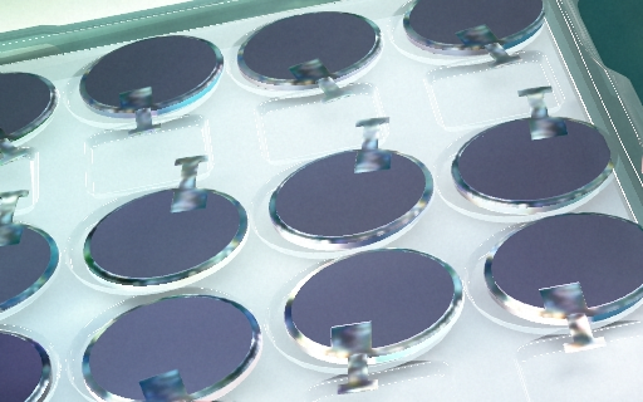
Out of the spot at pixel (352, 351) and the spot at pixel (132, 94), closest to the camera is the spot at pixel (352, 351).
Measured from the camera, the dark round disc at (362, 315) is 0.517m away.
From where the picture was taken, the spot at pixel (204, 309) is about 0.530m away.
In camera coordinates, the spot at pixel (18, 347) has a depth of 0.529m.
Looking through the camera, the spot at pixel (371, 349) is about 0.505m away.
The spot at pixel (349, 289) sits 0.528m from the camera.
